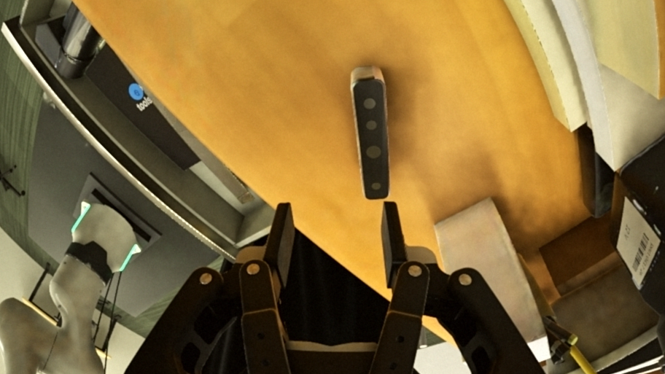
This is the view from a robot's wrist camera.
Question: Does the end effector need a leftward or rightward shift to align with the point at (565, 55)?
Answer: right

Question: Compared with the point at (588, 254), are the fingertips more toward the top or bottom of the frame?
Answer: top

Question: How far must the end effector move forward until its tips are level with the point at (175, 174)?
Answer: approximately 19.9cm

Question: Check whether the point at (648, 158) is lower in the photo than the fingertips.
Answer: no

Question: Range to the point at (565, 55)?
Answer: approximately 12.1cm

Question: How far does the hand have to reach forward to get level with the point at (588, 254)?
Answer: approximately 2.2cm

